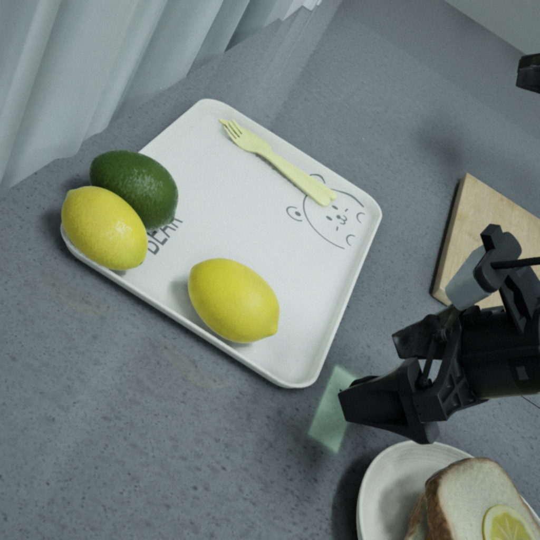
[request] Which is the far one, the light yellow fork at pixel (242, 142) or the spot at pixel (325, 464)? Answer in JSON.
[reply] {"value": "light yellow fork at pixel (242, 142)"}
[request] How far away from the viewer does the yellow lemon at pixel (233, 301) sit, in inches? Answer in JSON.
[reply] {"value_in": 25.0}
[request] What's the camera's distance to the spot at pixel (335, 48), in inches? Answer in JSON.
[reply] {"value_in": 50.5}
